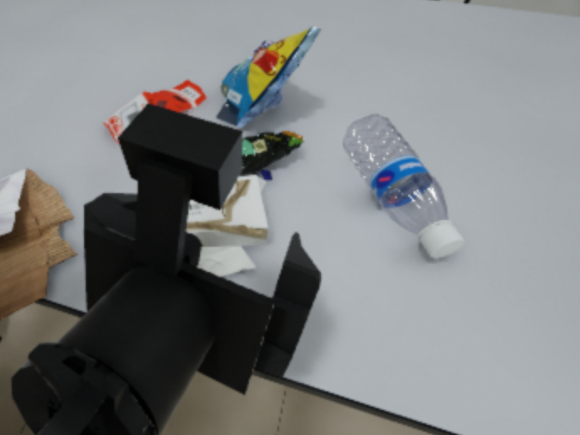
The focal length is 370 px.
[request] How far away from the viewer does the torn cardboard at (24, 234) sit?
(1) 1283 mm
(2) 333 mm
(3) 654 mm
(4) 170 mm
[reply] 2
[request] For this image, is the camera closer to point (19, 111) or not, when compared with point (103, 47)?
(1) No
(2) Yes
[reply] 2
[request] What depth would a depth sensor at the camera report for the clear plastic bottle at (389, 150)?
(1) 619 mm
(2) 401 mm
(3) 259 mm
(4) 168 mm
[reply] 2
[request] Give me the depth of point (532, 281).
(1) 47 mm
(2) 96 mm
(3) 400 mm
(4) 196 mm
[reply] 3
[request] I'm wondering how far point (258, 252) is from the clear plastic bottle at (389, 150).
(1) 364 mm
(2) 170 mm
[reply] 2
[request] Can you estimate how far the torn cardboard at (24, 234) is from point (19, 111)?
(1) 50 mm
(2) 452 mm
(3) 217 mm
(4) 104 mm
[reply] 3
